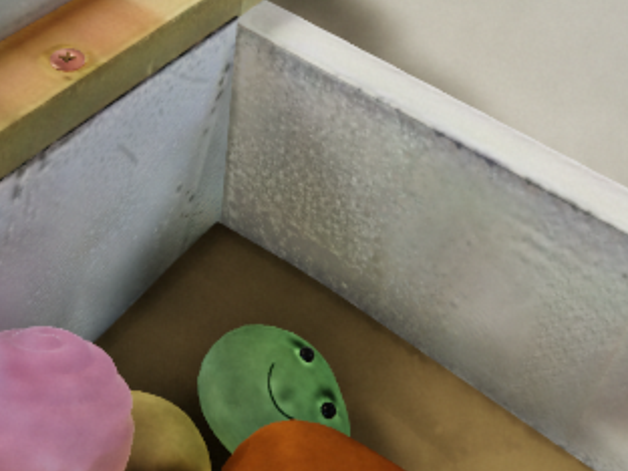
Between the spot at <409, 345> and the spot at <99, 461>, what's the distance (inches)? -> 3.7 inches.
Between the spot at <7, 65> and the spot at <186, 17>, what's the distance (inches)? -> 1.6 inches.
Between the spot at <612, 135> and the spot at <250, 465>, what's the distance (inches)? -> 38.1 inches.
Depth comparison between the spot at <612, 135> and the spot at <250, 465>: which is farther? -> The spot at <612, 135>.
